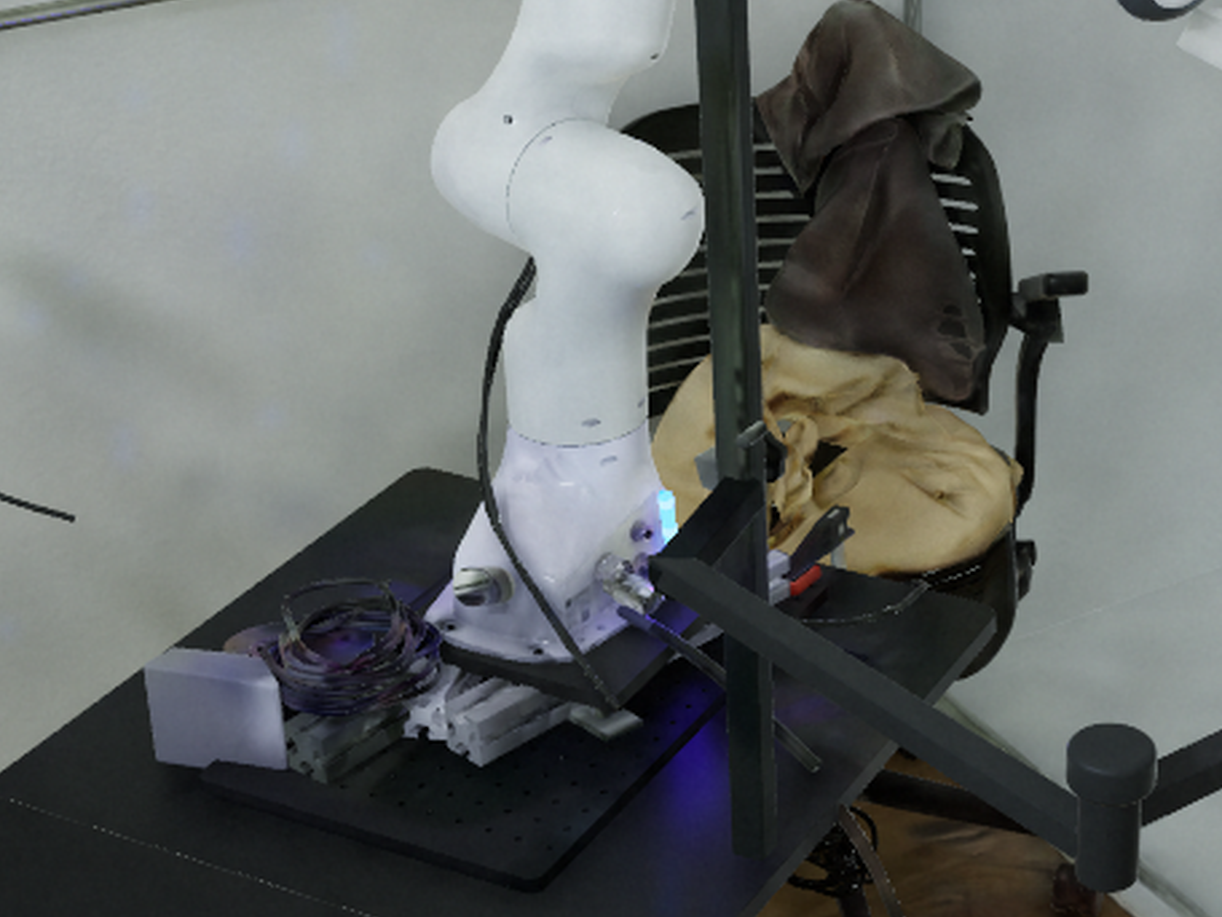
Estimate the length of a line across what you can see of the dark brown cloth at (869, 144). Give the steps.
Real size ≈ 38.1 cm
Edge pixels: (868, 0), (872, 353)
Size in pixels = sqrt((872 - 868)^2 + (353 - 0)^2) = 353 px
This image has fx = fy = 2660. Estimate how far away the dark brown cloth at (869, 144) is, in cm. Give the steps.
Depth = focal length * real size / size in pixels = 2660 * 38.1 / 353 = 287.1 cm
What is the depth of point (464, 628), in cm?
206.0
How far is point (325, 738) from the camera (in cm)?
195.6
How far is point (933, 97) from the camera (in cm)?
281.2
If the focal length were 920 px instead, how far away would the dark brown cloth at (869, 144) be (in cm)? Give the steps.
Depth = focal length * real size / size in pixels = 920 * 38.1 / 353 = 99.3 cm
